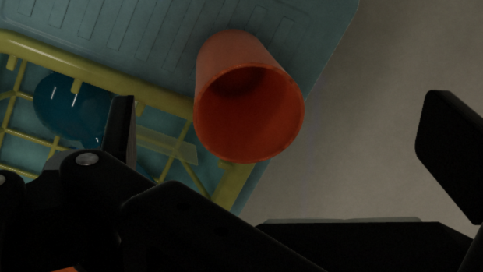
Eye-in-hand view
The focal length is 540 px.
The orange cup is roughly 40 millimeters across.
